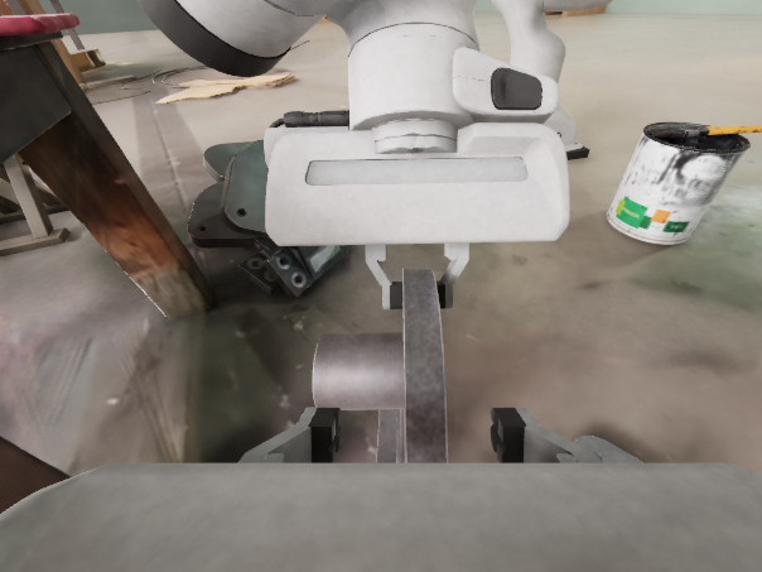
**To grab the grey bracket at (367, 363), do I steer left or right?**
Left

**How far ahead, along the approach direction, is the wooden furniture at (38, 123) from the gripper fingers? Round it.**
Around 8 cm

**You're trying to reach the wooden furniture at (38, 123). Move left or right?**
Left

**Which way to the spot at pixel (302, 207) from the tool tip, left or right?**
Left

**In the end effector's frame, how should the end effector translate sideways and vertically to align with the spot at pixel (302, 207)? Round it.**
7 cm to the left, then 10 cm up

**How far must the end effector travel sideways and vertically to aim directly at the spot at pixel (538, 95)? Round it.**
7 cm to the right, then 17 cm up

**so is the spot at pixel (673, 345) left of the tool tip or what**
Nope

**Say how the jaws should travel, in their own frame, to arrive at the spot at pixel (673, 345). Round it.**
31 cm to the right, then 5 cm down, then 23 cm forward

